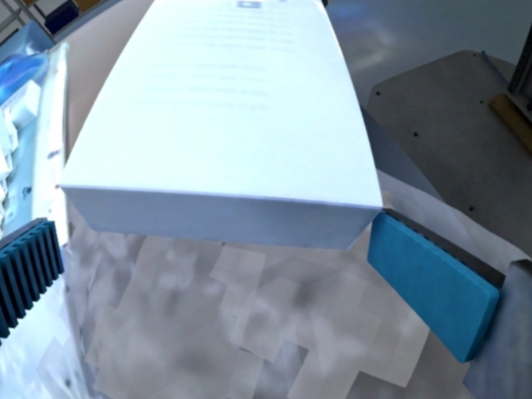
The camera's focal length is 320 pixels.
(1) How far must the end effector move forward until its tips are level with the surface at (140, 90)?
a. 2.5 cm b. 1.2 cm
Solution: a
(2) distance gripper fingertips→the surface at (224, 54)?
a. 12.8 cm b. 3.9 cm c. 7.0 cm d. 23.4 cm
Solution: c
(3) Is the surface at (257, 62) positioned to the left or right of the gripper in this frame?
a. left b. right
Solution: b
